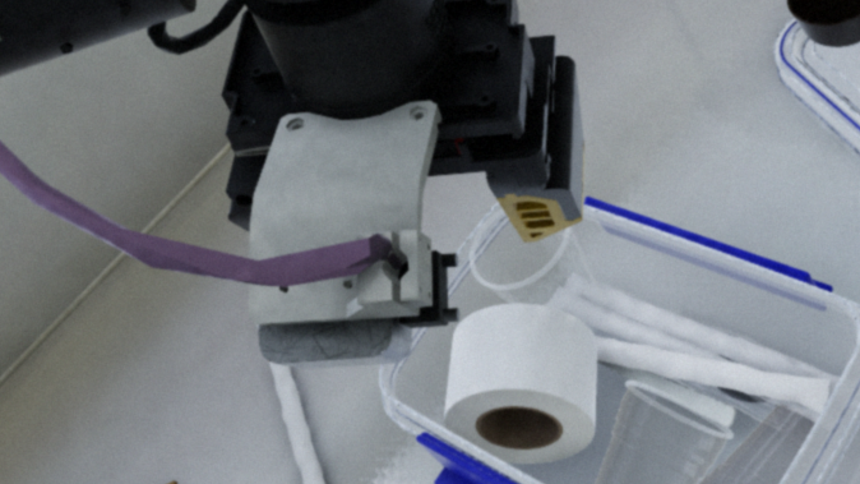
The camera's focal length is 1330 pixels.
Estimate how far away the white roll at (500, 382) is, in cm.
56.1
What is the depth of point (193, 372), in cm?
72.1
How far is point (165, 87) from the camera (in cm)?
79.3
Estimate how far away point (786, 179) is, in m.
0.62
